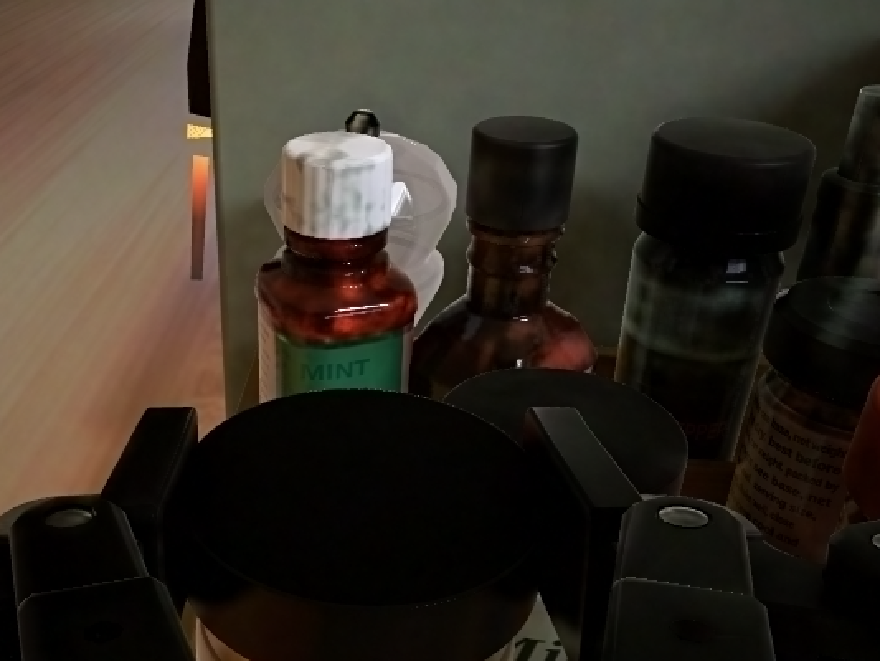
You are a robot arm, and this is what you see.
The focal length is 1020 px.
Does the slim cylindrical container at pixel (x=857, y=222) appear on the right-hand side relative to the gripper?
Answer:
Yes.
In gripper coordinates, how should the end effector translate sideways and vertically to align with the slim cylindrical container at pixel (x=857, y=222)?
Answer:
145 mm right / 14 mm up.
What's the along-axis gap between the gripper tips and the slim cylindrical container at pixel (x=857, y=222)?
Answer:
145 mm.
